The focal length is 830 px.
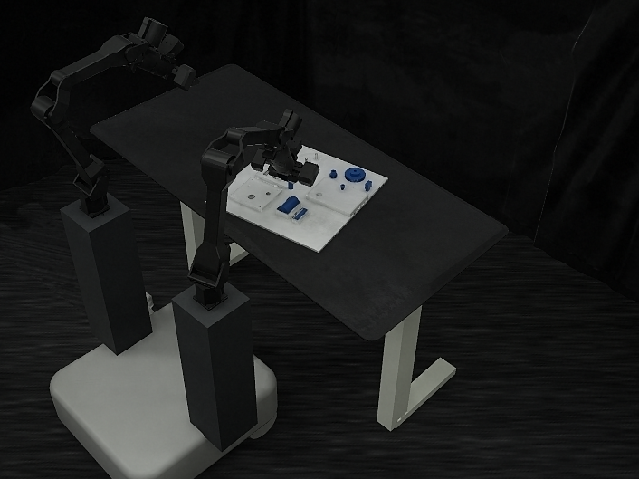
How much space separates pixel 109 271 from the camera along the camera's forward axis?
240.3 cm

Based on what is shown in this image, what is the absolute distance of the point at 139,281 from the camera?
99.24 inches

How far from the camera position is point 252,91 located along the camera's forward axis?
9.233 feet

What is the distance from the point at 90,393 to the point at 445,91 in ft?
5.557

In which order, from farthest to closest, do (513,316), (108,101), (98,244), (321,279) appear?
(108,101) > (513,316) > (98,244) > (321,279)

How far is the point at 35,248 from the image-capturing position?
331.3 centimetres

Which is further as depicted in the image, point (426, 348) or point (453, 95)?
point (453, 95)

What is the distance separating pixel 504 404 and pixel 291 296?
2.889 ft

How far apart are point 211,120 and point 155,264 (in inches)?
31.69

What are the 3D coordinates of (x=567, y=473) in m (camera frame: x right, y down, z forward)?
(0.775, 0.731, 2.571)

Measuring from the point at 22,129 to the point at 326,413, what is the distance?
177.8cm

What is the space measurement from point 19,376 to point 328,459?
1102 millimetres

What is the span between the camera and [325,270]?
2.166 m

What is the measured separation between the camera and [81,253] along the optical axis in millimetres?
2390

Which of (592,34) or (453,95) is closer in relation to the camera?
(592,34)

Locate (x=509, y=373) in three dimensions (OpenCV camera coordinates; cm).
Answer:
(66.0, 46.6, 286.6)

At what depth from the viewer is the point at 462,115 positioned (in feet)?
10.454

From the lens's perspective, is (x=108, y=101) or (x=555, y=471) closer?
(x=555, y=471)

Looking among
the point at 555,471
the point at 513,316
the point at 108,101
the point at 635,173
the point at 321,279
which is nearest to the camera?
the point at 321,279

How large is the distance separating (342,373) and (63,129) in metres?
1.284

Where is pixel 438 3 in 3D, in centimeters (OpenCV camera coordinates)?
(42.3, -83.8, 293.8)

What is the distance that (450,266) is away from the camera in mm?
2182

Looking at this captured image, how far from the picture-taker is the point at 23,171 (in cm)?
356.6
